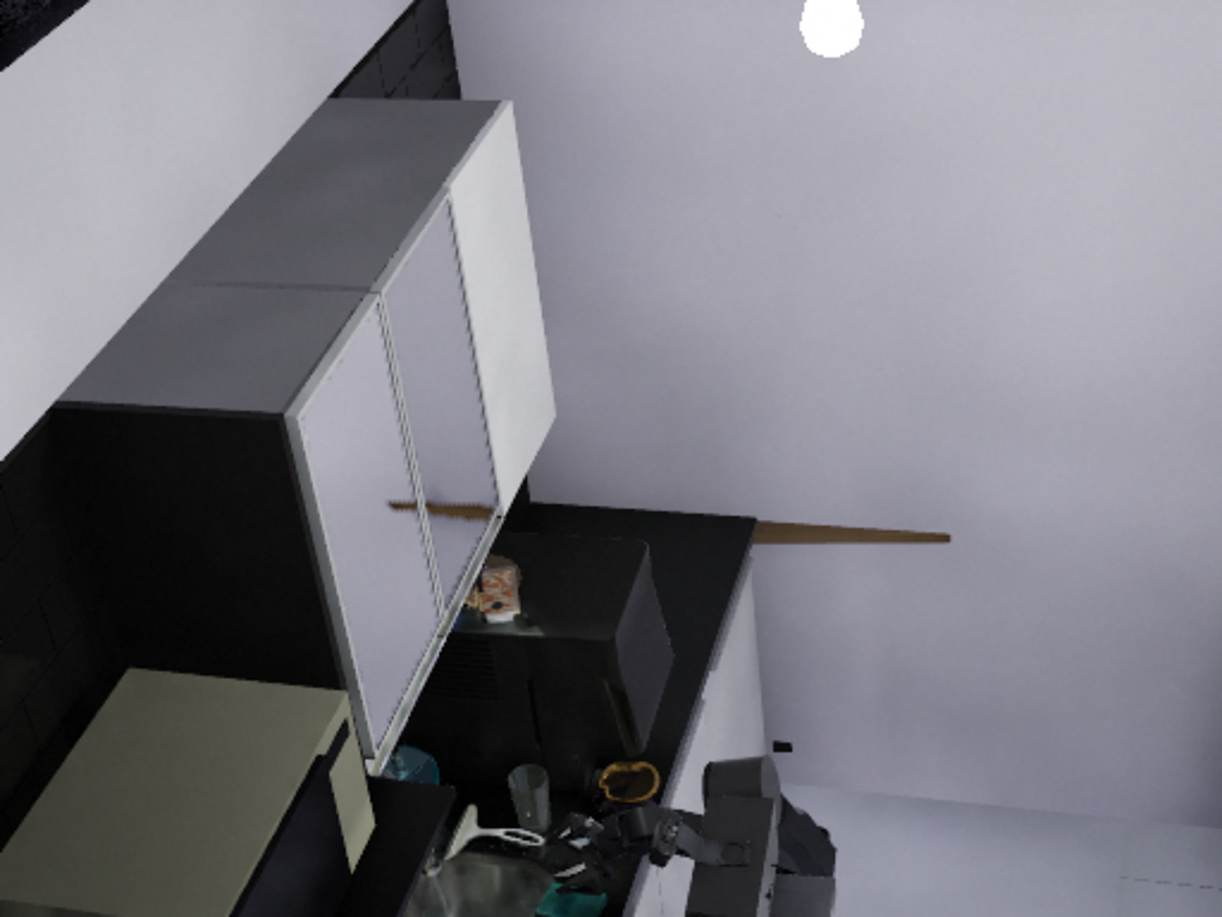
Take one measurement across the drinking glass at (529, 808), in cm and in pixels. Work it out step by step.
True span ~ 13.3 cm
Edges: (527, 764), (531, 833)
Span in the image = sqrt((531 - 527)**2 + (833 - 764)**2) = 69 px
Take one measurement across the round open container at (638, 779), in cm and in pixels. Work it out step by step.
True span ~ 11.6 cm
Edges: (599, 789), (658, 789)
Span in the image = 658 - 599 = 59 px
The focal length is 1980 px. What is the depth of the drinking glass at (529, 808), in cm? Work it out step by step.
Distance from the camera = focal length * true span / span in the image = 1980 * 13.3 / 69 = 381.7 cm
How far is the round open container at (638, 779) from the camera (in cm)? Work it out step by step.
Distance from the camera = focal length * true span / span in the image = 1980 * 11.6 / 59 = 389.3 cm
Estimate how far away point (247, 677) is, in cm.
296.2
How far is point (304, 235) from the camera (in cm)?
312.6
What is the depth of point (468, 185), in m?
3.31
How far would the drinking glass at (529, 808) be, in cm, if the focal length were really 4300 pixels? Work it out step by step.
Distance from the camera = focal length * true span / span in the image = 4300 * 13.3 / 69 = 828.8 cm
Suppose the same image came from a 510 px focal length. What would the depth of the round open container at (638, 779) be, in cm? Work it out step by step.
Distance from the camera = focal length * true span / span in the image = 510 * 11.6 / 59 = 100.3 cm
